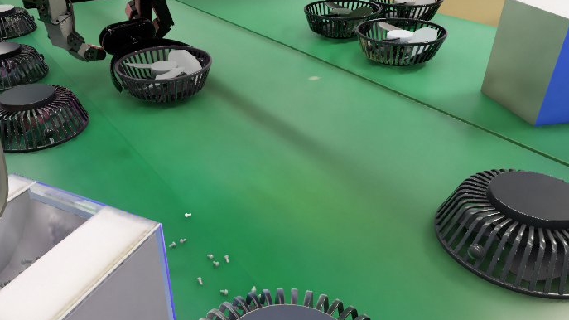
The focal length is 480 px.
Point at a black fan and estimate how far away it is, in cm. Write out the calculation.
Pixel: (394, 51)
Edges: (359, 42), (442, 42)
Apparent size = 442 − 359 = 83 px
Actual size ≈ 12.7 cm
Distance from the camera = focal length × actual size / apparent size = 480 × 12.7 / 83 = 73.4 cm
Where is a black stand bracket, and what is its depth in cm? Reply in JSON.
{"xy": [124, 39], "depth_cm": 76.5}
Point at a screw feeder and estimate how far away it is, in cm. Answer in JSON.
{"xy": [47, 311], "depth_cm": 20.7}
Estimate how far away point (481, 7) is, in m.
1.09
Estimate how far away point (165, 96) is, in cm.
71.0
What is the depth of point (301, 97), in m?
0.72
